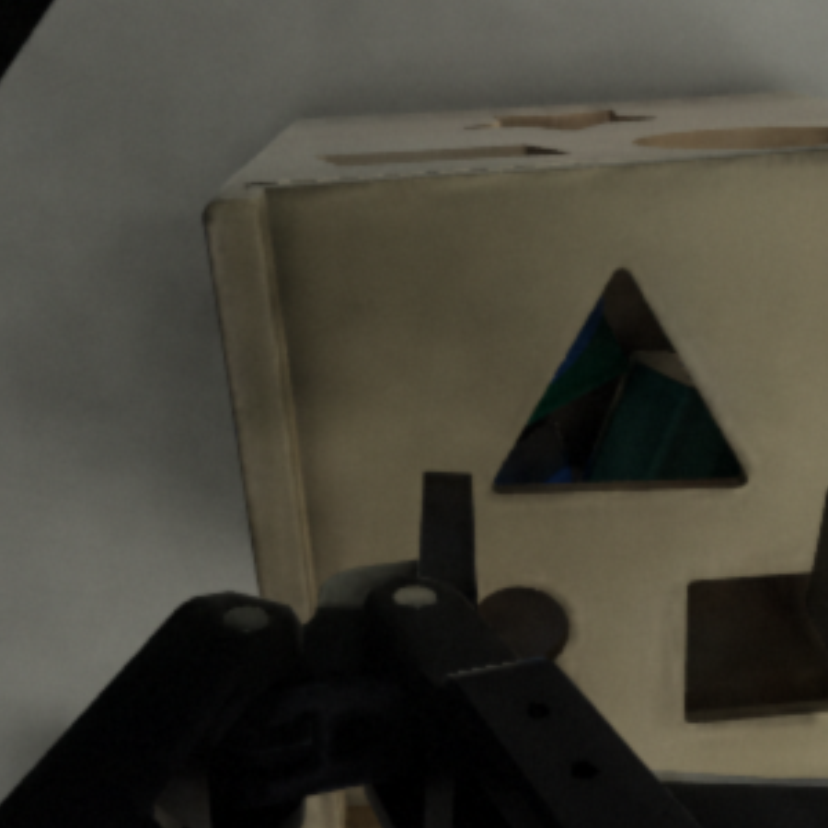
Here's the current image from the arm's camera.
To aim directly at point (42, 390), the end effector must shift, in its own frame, down.
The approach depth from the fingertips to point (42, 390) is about 167 mm.
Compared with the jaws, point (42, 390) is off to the left.
